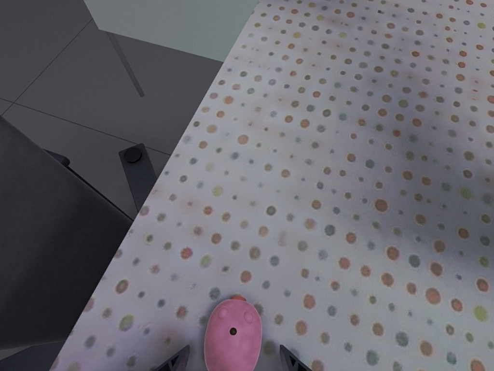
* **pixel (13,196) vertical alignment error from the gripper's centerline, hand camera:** Up 3.1 in
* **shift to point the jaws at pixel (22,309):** Left 5.5 in, up 0.0 in
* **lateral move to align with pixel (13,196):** Left 4.7 in
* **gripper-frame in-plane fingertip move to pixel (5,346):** Left 5.9 in, down 0.9 in
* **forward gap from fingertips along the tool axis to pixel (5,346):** 1.1 in
